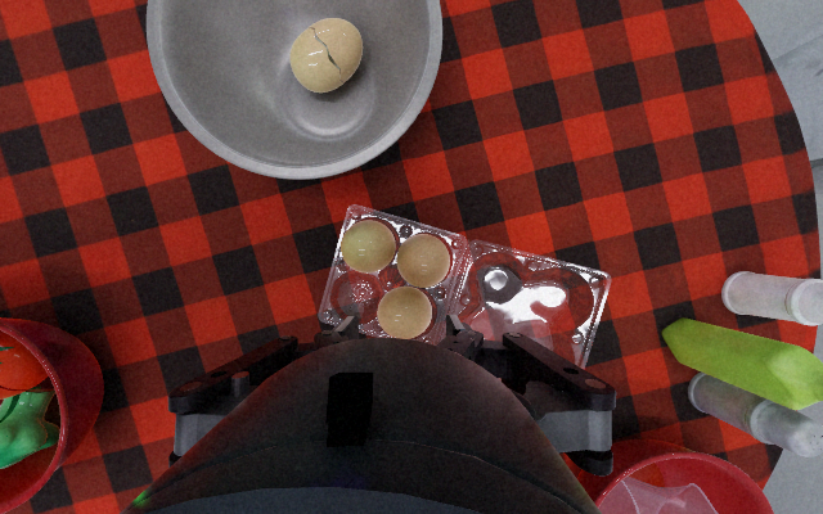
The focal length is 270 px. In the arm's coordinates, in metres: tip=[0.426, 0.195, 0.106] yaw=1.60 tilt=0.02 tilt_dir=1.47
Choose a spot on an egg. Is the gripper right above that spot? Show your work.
Egg: pixel (394, 314)
Going straight down, the gripper lands at: (403, 321)
Gap right in the picture ~ -0.007 m
Gap up in the picture ~ 0.005 m
Picture right, in the arm's axes = (cos(yaw), sin(yaw)) = (cos(1.60), sin(1.60)) = (-0.029, 1.000)
Picture up, in the arm's axes = (-sin(yaw), cos(yaw)) = (-1.000, -0.029)
Move = gap right * picture right + gap up * picture up = -0.007 * (-0.029, 1.000) + 0.005 * (-1.000, -0.029) = (-0.005, -0.007) m
Goal = tip + move = (0.426, 0.195) + (-0.005, -0.007) = (0.421, 0.188) m
Length of the move = sqrt((-0.005)**2 + (-0.007)**2) = 0.009 m
Lined up (within 0.02 m)? 0.009 < 0.02, so yes
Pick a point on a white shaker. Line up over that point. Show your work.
White shaker: pixel (738, 298)
Going straight down, the gripper lands at: (403, 321)
Gap right in the picture ~ 0.316 m
Gap up in the picture ~ 0.006 m
Picture right, in the arm's axes = (cos(yaw), sin(yaw)) = (cos(1.60), sin(1.60)) = (-0.029, 1.000)
Picture up, in the arm's axes = (-sin(yaw), cos(yaw)) = (-1.000, -0.029)
Move = gap right * picture right + gap up * picture up = 0.316 * (-0.029, 1.000) + 0.006 * (-1.000, -0.029) = (-0.015, 0.316) m
Goal = tip + move = (0.426, 0.195) + (-0.015, 0.316) = (0.411, 0.511) m
Length of the move = sqrt((-0.015)**2 + 0.316**2) = 0.316 m
Lined up to begin with (within 0.02 m)? 0.316 >= 0.02, so no
